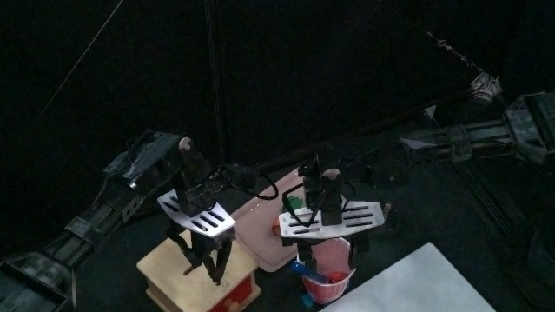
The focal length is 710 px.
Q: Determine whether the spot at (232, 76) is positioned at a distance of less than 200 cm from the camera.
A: Yes.
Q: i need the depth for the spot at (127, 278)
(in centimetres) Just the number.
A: 128.5
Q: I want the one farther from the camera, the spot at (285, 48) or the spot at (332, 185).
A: spot at (285, 48)
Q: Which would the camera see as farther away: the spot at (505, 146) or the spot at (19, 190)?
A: spot at (19, 190)
